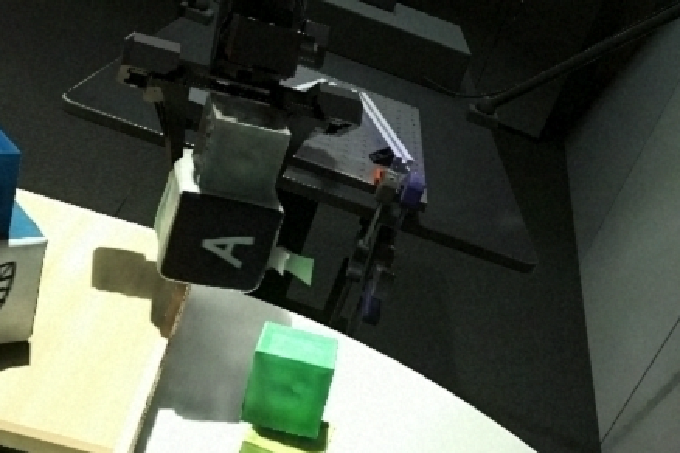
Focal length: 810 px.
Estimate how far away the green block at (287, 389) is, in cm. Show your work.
True span ≈ 7.4 cm
Opposite edges: (277, 429), (302, 330)
Span in the image = √((302 - 277)² + (429 - 330)²) = 102 px
Depth = focal length × true span / span in the image = 810 × 7.4 / 102 = 58.8 cm
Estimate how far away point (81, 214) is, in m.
0.723
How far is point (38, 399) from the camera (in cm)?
50.5
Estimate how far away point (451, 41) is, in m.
1.670
